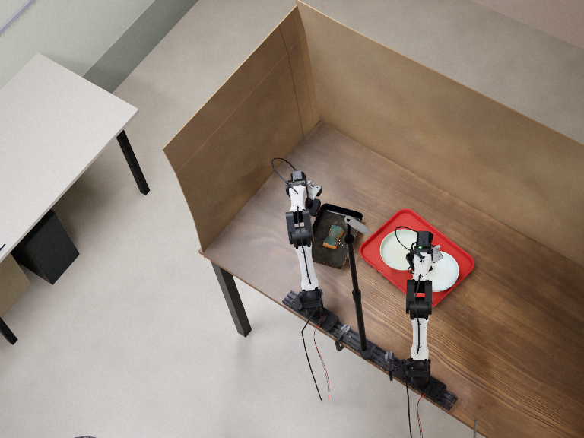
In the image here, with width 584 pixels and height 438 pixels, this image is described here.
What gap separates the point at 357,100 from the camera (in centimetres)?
449.9

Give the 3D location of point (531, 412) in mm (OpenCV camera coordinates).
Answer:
(885, 714, 4053)

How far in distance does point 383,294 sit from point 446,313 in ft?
0.859

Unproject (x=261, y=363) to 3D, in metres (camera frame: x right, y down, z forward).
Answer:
(-0.139, 0.672, 5.094)

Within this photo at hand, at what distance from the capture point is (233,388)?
5046 millimetres

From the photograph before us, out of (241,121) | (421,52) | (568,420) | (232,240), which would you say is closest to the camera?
(568,420)

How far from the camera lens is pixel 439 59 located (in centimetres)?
588.2

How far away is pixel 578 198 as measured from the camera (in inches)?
157.30

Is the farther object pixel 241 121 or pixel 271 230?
pixel 271 230

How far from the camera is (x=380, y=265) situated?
14.569ft

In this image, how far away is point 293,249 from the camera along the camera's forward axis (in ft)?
14.873

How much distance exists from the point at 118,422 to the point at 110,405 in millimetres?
94

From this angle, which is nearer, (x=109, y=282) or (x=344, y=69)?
(x=344, y=69)

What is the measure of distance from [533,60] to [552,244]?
174.3cm

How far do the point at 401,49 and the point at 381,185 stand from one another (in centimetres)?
153.4

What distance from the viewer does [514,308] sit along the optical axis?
4276 millimetres

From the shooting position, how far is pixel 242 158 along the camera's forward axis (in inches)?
175.11

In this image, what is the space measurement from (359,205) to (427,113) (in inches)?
22.45

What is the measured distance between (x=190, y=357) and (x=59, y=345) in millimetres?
650

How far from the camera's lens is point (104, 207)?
5.652 m

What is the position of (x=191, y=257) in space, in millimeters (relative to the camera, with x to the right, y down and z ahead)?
(-499, 190, 5435)

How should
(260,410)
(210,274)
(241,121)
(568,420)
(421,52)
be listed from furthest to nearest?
(421,52) > (210,274) > (260,410) > (241,121) > (568,420)

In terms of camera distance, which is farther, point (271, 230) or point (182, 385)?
point (182, 385)
